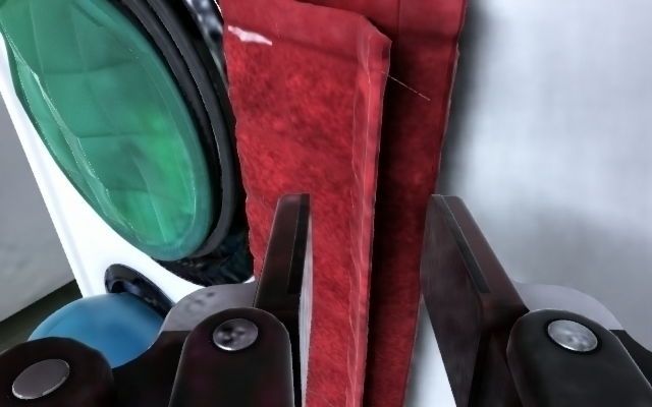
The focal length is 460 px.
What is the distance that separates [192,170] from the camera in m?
0.221

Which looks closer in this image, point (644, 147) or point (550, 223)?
point (644, 147)

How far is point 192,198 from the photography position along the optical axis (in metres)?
0.237

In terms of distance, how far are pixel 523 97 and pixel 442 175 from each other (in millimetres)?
37

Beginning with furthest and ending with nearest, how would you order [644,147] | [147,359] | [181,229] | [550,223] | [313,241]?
[181,229] > [313,241] > [550,223] > [644,147] > [147,359]

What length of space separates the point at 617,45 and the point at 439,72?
4.0 cm

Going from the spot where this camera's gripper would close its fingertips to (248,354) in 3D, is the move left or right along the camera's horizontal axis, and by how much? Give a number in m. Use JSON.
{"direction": "left", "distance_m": 0.016}

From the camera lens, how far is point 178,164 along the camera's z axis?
227 millimetres

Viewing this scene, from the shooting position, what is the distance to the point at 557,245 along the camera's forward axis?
139 mm

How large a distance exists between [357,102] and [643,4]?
66 mm

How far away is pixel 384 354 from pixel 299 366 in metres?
0.126

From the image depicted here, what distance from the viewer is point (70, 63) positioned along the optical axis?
0.762ft

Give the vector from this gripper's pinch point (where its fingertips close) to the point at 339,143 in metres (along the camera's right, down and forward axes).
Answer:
(-0.004, -0.025, 0.038)

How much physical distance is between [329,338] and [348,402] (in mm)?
33

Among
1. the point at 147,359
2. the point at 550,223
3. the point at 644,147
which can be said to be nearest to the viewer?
the point at 147,359

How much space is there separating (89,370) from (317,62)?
10.0 centimetres

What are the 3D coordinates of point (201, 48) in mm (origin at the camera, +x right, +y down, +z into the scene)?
(-58, -72, 213)

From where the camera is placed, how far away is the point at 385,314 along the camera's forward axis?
16.7 cm

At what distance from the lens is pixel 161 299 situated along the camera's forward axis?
37.0 cm

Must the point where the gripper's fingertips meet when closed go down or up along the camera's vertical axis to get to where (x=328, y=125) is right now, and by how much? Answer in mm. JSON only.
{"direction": "up", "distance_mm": 30}

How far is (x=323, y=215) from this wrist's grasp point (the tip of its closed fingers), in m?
0.058

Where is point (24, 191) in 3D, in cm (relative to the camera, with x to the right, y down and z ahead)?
(-41.8, -1.6, 64.2)

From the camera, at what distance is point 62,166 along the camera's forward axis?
33.6cm

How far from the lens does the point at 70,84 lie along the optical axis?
24.1cm

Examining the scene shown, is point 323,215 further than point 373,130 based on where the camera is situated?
Yes

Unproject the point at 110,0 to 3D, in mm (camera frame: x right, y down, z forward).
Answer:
(-99, -93, 211)
